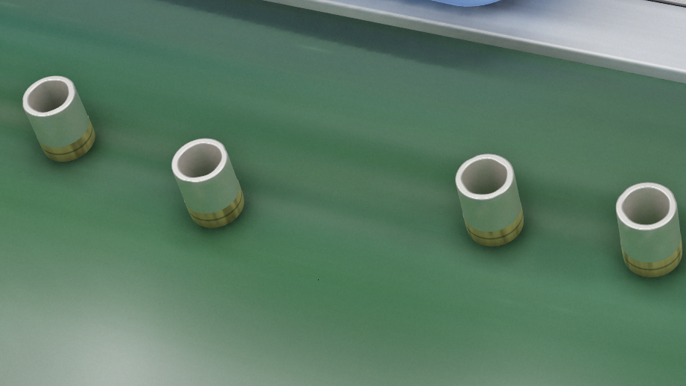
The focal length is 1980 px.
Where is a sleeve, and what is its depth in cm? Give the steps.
Position in the image: (651, 237)
Edges: (642, 182), (656, 276)
Size in the image = √((656 - 642)² + (276 - 182)²) = 95 px
True size ≈ 3.7 cm
Distance = focal length × true size / size in the image = 1980 × 3.7 / 95 = 77.1 cm
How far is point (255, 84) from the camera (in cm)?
86.9
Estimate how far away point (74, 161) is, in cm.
85.3
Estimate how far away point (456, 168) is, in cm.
81.9
